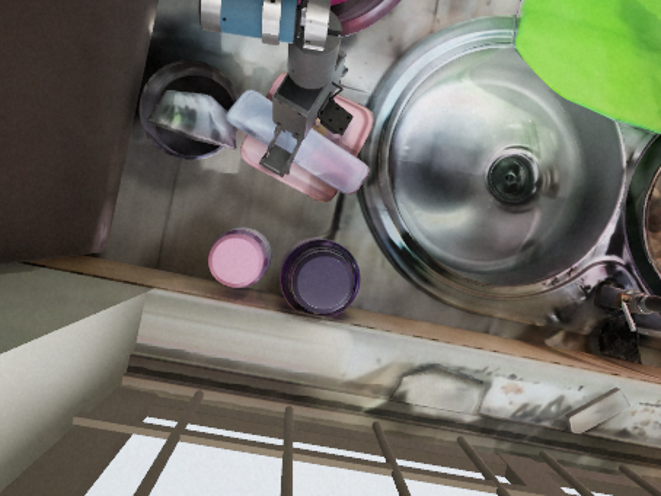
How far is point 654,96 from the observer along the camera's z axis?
1116mm

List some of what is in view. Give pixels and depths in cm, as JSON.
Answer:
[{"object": "silver metallic disc", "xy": [463, 131], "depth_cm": 126.7}, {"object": "milky cutlery case", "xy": [321, 160], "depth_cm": 102.5}]

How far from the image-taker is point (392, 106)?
110.2cm

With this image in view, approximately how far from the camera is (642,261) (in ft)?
4.220

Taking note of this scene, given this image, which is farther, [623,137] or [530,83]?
[530,83]

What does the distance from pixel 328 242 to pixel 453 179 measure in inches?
16.56

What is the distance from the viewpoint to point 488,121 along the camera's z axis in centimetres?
126.8

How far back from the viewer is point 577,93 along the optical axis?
1121mm

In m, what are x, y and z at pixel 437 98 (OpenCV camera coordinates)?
(0.180, -0.251, 1.258)

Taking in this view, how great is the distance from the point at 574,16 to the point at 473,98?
217 millimetres

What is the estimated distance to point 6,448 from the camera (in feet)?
1.545

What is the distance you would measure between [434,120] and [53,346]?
865mm

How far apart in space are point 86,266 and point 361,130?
1.308 feet

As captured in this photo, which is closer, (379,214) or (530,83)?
(379,214)

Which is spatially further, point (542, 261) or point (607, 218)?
point (542, 261)

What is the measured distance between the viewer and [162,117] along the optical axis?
3.291 ft

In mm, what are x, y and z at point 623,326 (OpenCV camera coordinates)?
(437, 117, 1101)

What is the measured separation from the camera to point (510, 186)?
130.0 centimetres
